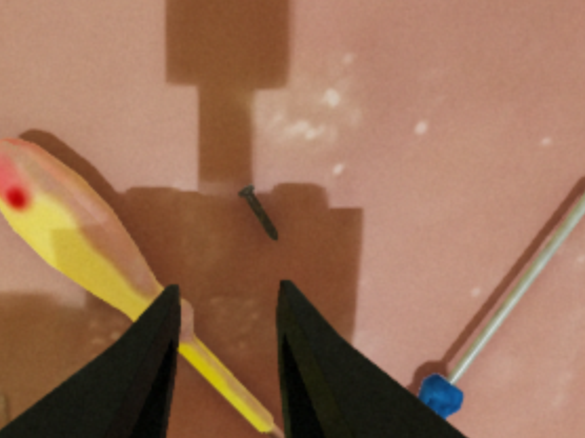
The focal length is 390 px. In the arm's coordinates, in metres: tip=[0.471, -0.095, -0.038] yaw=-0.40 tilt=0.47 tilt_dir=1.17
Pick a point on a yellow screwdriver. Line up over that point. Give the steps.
Yellow screwdriver: pixel (78, 239)
Going straight down, the gripper lands at: (229, 266)
Error right in the image ≈ -0.049 m
Error up in the image ≈ 0.014 m
Image right, in the arm's axes = (cos(yaw), sin(yaw)) = (cos(-0.40), sin(-0.40)) = (0.921, -0.389)
Image up, in the arm's axes = (-sin(yaw), cos(yaw)) = (0.389, 0.921)
Move = error right · image right + error up · image up = -0.049 · (0.921, -0.389) + 0.014 · (0.389, 0.921) = (-0.040, 0.032) m
New position = tip + move = (0.471, -0.095) + (-0.040, 0.032) = (0.431, -0.063) m
Length of the move = √((-0.040)² + 0.032²) = 0.051 m
Lined up to begin with (within 0.02 m)? 0.051 ≥ 0.02, so no
